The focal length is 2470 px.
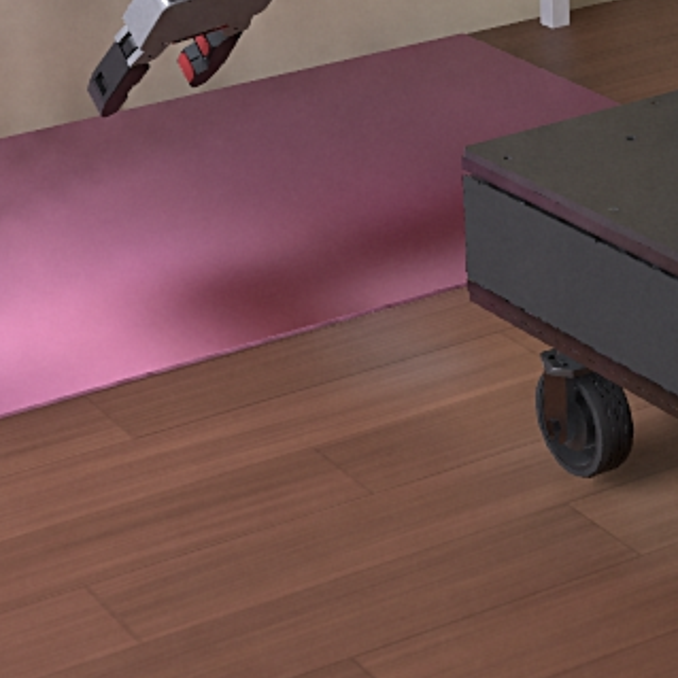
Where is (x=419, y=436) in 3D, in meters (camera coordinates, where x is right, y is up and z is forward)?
(0.099, -0.120, 3.034)

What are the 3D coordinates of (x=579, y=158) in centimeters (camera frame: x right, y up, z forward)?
(26.3, 19.8, 270.6)

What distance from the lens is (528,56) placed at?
4.367m

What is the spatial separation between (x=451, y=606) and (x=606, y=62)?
6.081ft

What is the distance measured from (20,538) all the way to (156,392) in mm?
397

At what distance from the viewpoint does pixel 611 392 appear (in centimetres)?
280.6

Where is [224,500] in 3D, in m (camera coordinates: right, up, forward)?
(-0.135, -0.190, 2.913)

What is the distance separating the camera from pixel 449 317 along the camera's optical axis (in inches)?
132.07

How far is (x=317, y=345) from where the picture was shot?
3297 millimetres

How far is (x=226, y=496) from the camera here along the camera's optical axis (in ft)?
9.586

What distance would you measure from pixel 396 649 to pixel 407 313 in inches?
34.11

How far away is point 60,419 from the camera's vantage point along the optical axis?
313.7 centimetres

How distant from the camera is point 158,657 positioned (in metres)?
2.601

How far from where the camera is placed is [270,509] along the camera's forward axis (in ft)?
9.470

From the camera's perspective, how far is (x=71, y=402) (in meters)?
3.180
